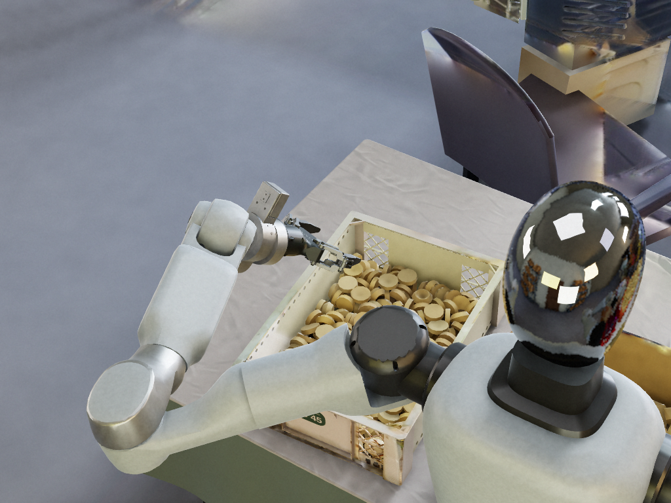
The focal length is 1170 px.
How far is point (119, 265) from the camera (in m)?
3.467
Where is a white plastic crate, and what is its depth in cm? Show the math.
Location: (403, 248)
Edges: (370, 216), (500, 319)
Span in the image = sqrt((500 - 370)**2 + (319 - 216)**2) = 166 px
Physical span ~ 31.6 cm
Distance from the camera = focal length * physical span / span in the image = 1170 * 31.6 / 166 = 222.7 cm
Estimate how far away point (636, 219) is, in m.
1.175
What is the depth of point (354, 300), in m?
2.211
